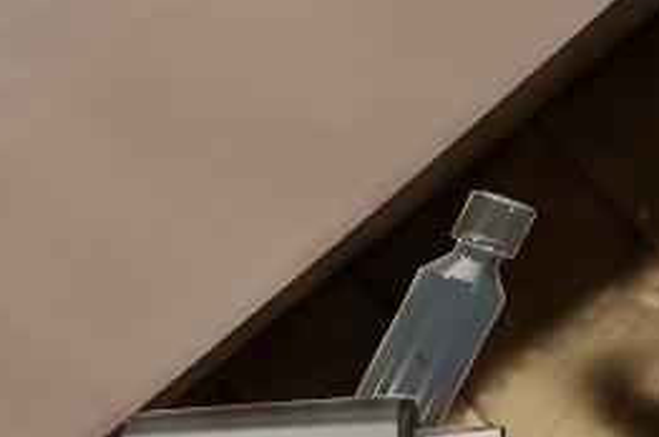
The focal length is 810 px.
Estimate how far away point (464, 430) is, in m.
0.065
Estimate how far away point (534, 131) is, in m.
0.318
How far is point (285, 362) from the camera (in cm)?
34.4
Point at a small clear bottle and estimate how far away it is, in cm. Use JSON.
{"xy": [451, 295], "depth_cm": 30.2}
